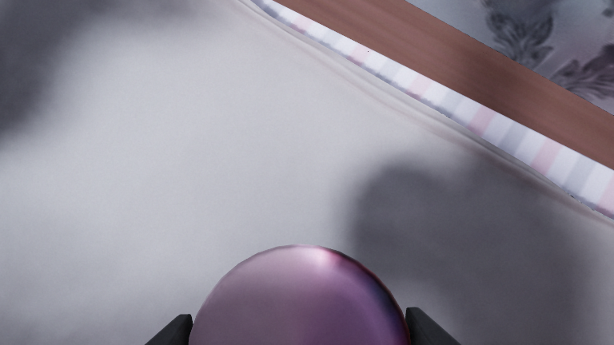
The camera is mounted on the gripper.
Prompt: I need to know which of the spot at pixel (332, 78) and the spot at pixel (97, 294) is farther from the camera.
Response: the spot at pixel (332, 78)

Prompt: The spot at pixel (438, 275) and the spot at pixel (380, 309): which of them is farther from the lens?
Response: the spot at pixel (438, 275)

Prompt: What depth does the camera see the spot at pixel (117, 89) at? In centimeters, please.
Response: 26.3cm

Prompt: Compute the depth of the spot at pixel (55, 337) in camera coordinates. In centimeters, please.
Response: 22.3cm

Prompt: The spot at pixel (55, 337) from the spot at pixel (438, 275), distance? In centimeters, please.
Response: 21.0cm

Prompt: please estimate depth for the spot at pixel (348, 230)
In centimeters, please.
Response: 24.1cm

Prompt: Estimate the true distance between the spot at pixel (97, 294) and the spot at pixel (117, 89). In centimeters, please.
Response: 12.3cm

